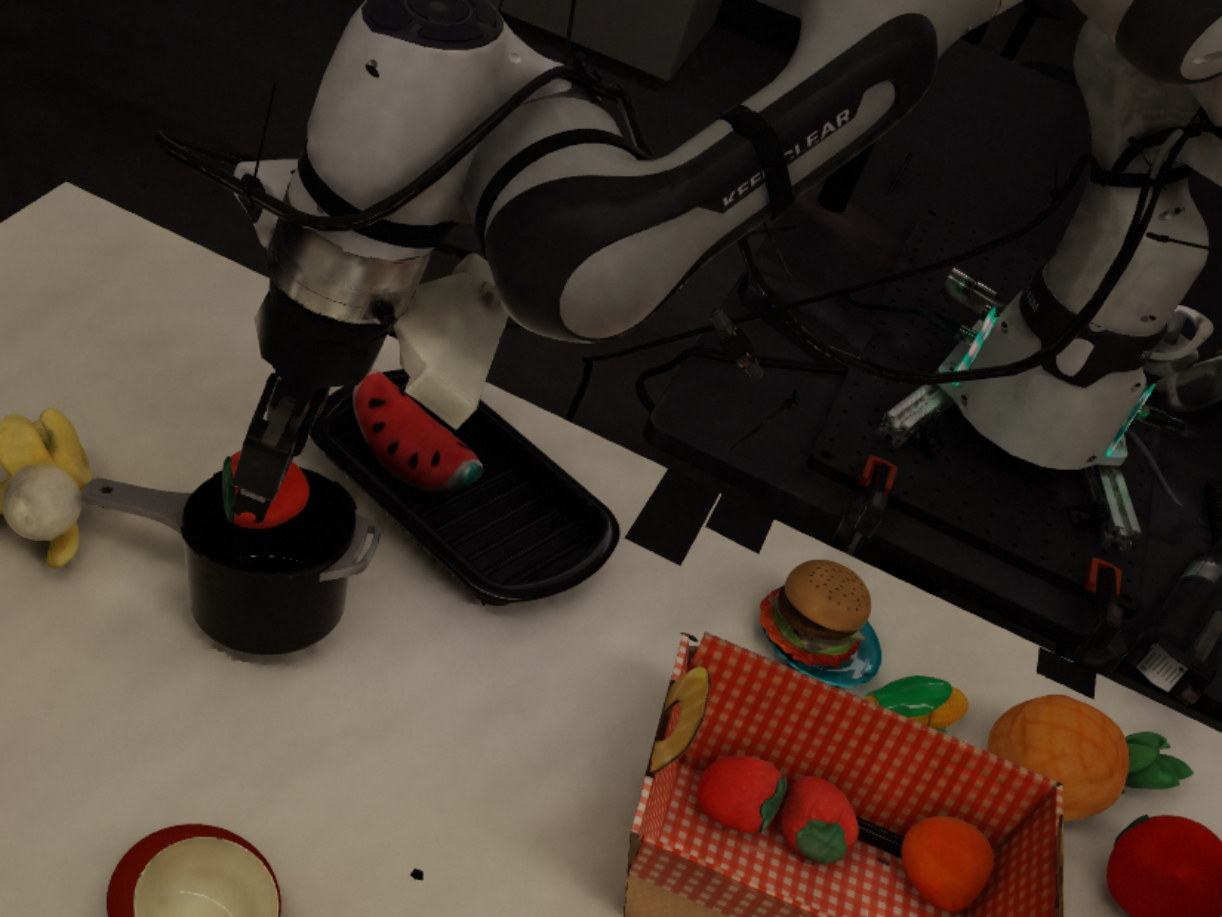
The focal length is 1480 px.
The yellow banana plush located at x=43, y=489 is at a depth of 98 cm.
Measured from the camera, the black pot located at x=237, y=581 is 94 cm away.
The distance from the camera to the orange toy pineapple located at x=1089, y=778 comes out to 103 cm.
